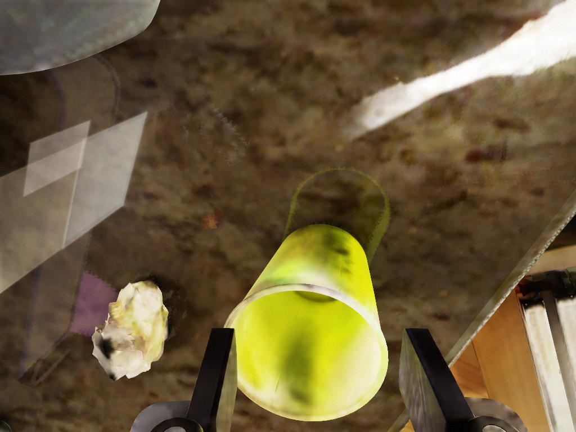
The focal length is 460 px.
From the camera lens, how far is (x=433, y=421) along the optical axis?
110 millimetres

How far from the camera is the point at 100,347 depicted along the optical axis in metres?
0.302

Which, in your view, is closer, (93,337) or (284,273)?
(284,273)

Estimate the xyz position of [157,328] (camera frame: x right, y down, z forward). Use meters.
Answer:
(-0.091, 0.079, 0.323)

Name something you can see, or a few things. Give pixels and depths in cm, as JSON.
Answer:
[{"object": "crumpled paper towel", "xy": [131, 322], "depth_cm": 30.8}, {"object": "yellow green cup", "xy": [316, 343], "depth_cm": 27.5}]

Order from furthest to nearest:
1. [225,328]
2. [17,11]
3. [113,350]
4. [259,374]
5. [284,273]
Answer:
1. [113,350]
2. [259,374]
3. [284,273]
4. [225,328]
5. [17,11]

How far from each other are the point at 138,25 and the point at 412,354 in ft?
0.368

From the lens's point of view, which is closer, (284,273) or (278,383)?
(284,273)

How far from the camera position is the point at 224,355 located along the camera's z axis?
0.399ft

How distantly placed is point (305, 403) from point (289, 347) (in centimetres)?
3.6

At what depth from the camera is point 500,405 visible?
4.30 inches

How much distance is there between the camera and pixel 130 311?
0.309 metres

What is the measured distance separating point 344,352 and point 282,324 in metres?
0.042

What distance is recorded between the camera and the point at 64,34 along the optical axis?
8.5 centimetres

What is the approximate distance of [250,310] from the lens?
0.837ft

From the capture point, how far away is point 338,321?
11.16 inches

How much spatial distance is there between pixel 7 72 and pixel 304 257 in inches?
6.79

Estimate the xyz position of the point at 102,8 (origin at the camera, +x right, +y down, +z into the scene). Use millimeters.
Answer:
(-37, -42, 93)
